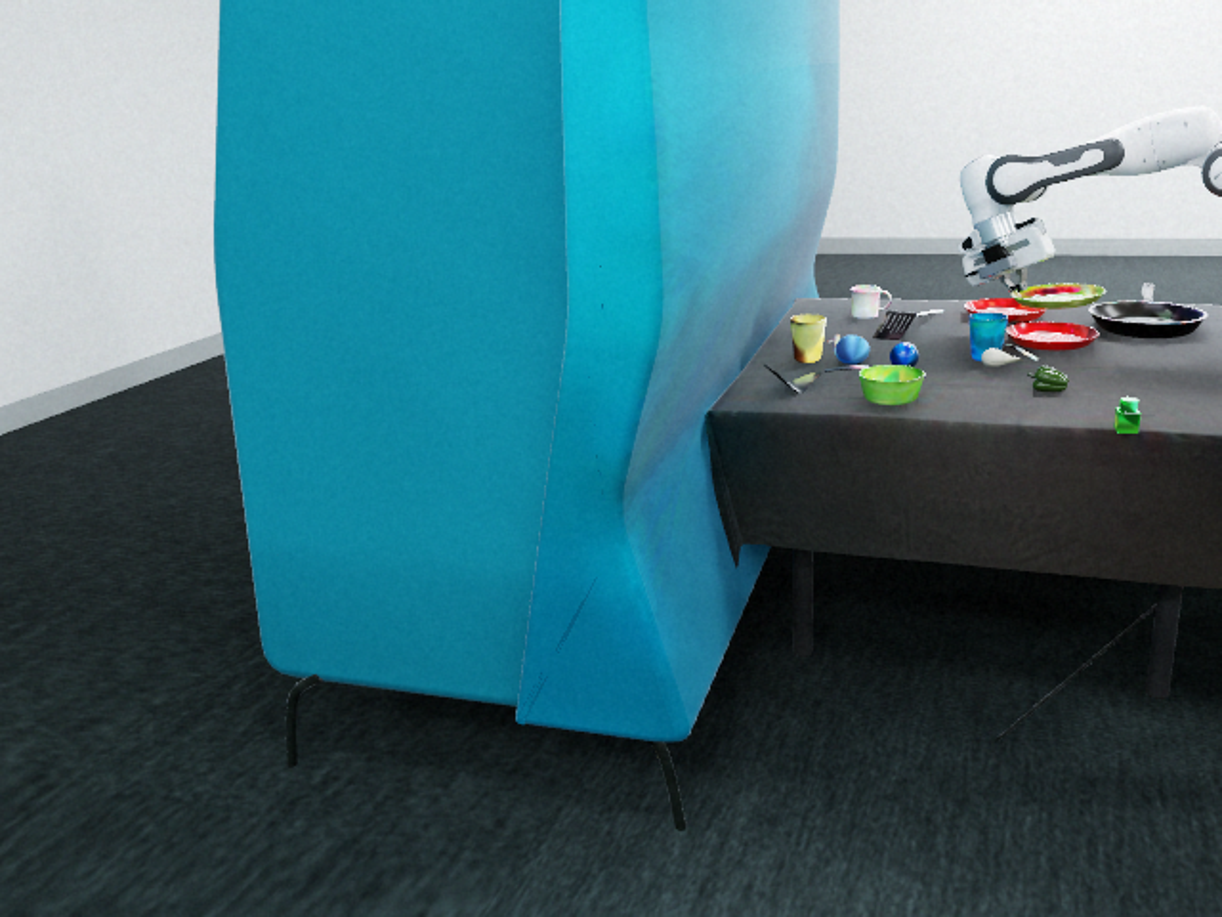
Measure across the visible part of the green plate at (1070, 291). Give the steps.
True size ≈ 19.0 cm
Edges: (1014, 299), (1105, 293)
Size in pixels = √((1105 - 1014)² + (299 - 293)²) = 91 px
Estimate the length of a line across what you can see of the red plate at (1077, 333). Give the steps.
True size ≈ 18.6 cm
Edges: (1010, 337), (1097, 337)
Size in pixels = 1097 - 1010 = 87 px
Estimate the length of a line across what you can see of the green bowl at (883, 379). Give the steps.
True size ≈ 10.6 cm
Edges: (861, 384), (922, 384)
Size in pixels = 922 - 861 = 61 px
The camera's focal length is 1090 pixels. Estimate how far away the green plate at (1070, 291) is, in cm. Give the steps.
Distance = focal length · true size / size in pixels = 1090 · 19.0 / 91 = 227.6 cm
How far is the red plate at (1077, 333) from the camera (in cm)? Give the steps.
Distance = focal length · true size / size in pixels = 1090 · 18.6 / 87 = 233.0 cm
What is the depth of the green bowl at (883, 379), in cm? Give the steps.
Distance = focal length · true size / size in pixels = 1090 · 10.6 / 61 = 189.4 cm
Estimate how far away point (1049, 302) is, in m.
2.229
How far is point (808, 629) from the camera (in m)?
2.230
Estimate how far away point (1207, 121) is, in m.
2.063
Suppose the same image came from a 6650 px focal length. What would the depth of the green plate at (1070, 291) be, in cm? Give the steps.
Distance = focal length · true size / size in pixels = 6650 · 19.0 / 91 = 1388.5 cm
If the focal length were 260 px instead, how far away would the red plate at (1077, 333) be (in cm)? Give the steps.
Distance = focal length · true size / size in pixels = 260 · 18.6 / 87 = 55.6 cm
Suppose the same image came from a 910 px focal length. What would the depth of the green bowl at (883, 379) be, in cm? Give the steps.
Distance = focal length · true size / size in pixels = 910 · 10.6 / 61 = 158.1 cm
